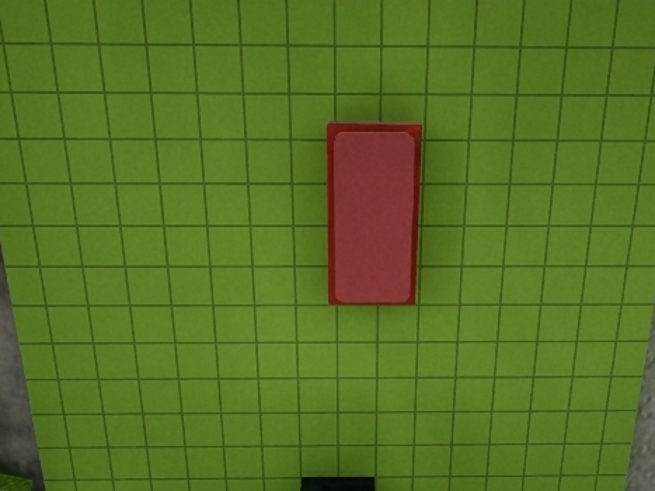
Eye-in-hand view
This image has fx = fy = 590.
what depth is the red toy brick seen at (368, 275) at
about 0.205 m
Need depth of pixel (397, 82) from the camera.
about 0.211 m
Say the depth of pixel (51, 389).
about 0.246 m
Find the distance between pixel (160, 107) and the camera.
about 0.216 m
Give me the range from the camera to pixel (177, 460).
about 0.253 m
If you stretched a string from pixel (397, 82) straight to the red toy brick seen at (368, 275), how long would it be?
about 0.070 m
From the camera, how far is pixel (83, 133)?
about 0.220 m
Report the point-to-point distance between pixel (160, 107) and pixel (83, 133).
about 0.030 m
